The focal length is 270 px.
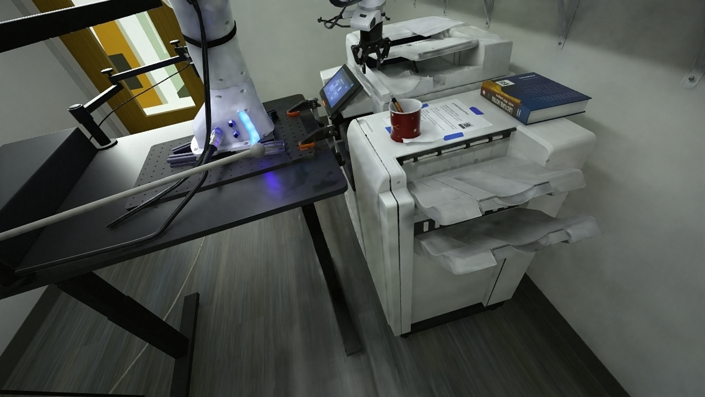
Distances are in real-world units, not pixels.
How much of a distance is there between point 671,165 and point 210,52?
46.22 inches

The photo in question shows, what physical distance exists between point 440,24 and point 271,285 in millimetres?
1598

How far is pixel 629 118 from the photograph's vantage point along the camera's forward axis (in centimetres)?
78.7

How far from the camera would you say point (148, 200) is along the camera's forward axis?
2.038ft

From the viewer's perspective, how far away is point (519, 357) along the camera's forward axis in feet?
4.008

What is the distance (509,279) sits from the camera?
1.137m

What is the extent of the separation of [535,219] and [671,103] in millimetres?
438

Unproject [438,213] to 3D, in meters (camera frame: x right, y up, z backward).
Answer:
(0.182, -0.032, -0.580)

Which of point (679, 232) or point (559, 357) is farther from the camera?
point (559, 357)

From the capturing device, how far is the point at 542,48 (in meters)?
1.001

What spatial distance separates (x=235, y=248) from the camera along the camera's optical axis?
1.896 meters

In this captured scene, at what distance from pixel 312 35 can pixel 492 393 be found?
2875 mm

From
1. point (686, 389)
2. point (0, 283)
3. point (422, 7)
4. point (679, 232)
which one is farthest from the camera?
point (422, 7)

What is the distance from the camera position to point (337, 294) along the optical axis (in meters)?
1.399

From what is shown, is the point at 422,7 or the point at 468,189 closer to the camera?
the point at 468,189

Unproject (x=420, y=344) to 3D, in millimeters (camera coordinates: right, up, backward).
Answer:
(325, -700, -1306)

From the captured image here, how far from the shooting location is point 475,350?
49.66 inches
